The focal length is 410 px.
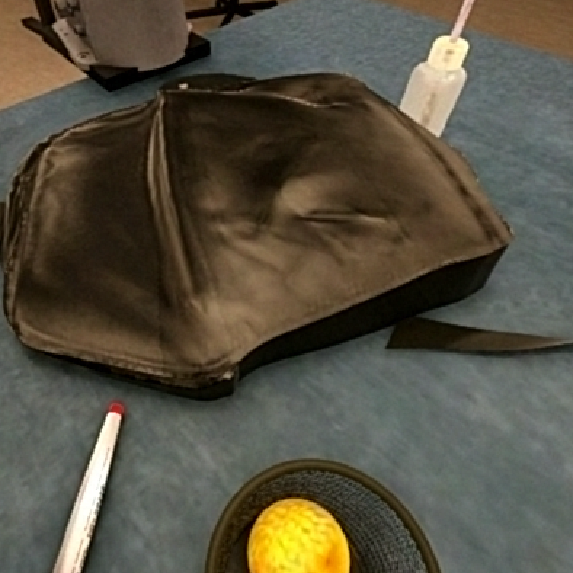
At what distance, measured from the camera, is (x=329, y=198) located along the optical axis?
33.3 cm

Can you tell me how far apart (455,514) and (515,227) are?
282 mm

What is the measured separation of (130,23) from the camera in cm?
50.2

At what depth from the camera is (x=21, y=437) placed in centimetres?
25.0

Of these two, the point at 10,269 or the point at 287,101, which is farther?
the point at 287,101

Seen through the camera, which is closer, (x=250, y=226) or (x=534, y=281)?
(x=250, y=226)

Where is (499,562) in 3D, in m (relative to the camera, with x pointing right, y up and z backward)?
(0.117, -0.158, -0.250)

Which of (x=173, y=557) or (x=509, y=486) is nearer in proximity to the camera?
(x=173, y=557)

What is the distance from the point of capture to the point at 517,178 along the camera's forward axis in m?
0.484

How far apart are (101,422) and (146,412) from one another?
0.102 ft

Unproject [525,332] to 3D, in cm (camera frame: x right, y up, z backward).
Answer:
(18.2, -3.7, -35.6)

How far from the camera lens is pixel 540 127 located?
1.814ft

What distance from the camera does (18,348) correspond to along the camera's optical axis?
28.9 cm

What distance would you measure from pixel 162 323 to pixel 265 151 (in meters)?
0.173

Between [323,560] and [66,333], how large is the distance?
0.214 meters

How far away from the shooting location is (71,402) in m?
0.270

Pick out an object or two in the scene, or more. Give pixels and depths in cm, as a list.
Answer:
- dark backpack (304,249): 30.3 cm
- yellow ball (306,566): 18.8 cm
- white marker (85,509): 21.9 cm

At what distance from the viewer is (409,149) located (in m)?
0.384
